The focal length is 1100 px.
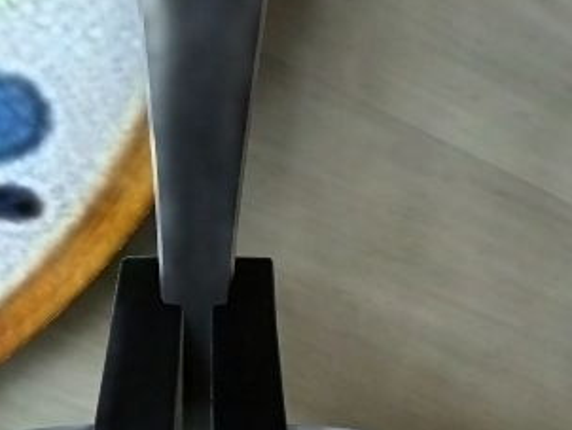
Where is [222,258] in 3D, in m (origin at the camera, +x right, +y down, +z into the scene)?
(-0.007, 0.004, 0.113)

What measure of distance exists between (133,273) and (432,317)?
0.284ft

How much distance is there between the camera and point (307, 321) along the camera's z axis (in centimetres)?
19.4

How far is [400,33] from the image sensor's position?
0.549 ft

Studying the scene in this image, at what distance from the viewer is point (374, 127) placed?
0.175m

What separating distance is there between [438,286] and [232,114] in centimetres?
9.3

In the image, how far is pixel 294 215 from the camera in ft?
0.600

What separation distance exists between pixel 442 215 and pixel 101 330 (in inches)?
2.47

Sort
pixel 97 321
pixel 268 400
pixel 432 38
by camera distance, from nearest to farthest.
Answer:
1. pixel 268 400
2. pixel 432 38
3. pixel 97 321

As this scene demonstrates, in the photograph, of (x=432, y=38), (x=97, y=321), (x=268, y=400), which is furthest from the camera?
(x=97, y=321)

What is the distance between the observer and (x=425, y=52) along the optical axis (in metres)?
0.169

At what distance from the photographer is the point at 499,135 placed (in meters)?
0.177

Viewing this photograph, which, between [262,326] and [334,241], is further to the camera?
[334,241]

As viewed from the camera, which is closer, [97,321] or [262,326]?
[262,326]

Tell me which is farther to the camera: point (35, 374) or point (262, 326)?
point (35, 374)

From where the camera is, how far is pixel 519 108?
0.573 ft

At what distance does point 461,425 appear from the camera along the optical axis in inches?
8.18

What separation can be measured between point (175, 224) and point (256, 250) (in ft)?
0.248

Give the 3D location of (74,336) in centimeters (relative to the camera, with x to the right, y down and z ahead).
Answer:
(-3.8, 2.2, 19.4)

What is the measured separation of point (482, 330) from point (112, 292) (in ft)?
0.214

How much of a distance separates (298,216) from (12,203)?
0.157ft

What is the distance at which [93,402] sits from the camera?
202 mm

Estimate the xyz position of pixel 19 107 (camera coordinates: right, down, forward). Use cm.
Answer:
(-3.8, -1.5, 15.5)
